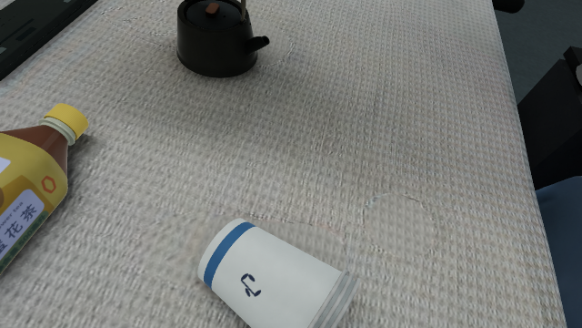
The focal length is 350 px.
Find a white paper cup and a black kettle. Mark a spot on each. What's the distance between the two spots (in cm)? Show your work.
White paper cup: at (262, 279), depth ≈ 22.3 cm
Black kettle: at (240, 39), depth ≈ 39.3 cm
Difference in the image plane ≈ 21.7 cm
Depth difference = 39.3 - 22.3 = 17.0 cm
Distance = √(difference in the image plane² + depth difference²) = √(21.7² + 17.0²) = 27.6 cm
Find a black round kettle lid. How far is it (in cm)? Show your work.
Pixel: (214, 13)
Opposite edges: (186, 15), (240, 15)
Size in the image = 240 - 186 = 54 px
True size ≈ 6.1 cm
Distance from the camera = focal length · true size / size in the image = 350 · 6.1 / 54 = 39.5 cm
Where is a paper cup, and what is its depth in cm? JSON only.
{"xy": [336, 318], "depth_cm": 20.6}
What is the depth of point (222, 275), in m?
0.232
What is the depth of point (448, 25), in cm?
55.5
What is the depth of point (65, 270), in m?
0.264
